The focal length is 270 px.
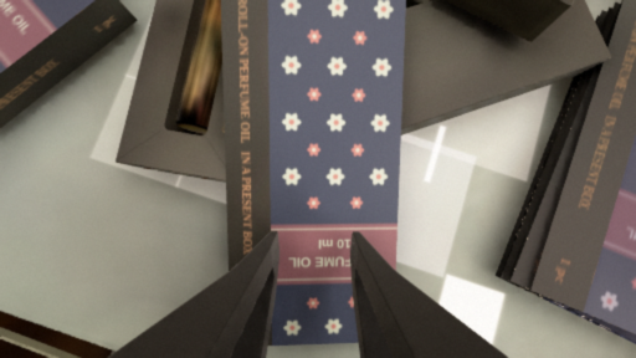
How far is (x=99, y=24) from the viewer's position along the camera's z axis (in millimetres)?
139

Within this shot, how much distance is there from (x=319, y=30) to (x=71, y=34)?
0.13 m

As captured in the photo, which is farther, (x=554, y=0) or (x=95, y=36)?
(x=95, y=36)

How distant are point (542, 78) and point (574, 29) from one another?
33 millimetres

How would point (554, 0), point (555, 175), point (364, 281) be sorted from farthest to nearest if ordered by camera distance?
point (555, 175), point (554, 0), point (364, 281)

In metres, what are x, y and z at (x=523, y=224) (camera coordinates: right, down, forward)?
(0.106, 0.023, 0.137)

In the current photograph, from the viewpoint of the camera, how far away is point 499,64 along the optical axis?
5.21 inches

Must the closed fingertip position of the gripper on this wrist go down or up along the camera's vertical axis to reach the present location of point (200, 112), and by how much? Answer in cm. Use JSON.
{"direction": "up", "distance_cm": 5.9}

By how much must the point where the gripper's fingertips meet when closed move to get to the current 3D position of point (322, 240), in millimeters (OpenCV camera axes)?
(3, 2, 12)

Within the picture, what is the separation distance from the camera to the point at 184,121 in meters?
0.13

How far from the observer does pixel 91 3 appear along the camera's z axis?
0.13 m

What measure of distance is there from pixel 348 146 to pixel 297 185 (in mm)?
29

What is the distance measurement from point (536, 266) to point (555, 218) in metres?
0.03

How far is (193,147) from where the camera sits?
0.412 ft

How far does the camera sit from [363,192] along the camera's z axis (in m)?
0.12

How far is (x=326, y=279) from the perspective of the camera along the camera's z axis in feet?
0.42

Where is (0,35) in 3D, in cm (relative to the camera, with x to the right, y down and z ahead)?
(-15.1, -6.8, 12.7)

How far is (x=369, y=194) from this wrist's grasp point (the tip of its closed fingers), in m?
0.03

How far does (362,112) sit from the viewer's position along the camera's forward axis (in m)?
0.12

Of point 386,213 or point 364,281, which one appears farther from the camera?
point 386,213

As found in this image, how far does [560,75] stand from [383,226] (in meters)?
0.12

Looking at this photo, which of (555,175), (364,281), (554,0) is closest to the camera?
(364,281)

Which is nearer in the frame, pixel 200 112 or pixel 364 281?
pixel 364 281

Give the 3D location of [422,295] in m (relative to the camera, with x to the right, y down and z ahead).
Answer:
(0.025, 0.028, 0.064)

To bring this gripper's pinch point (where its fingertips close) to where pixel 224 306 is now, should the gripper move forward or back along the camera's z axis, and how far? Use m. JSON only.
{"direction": "back", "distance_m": 0.054}

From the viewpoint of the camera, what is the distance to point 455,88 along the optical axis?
13.1 cm

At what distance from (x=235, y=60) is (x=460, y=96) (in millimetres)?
108
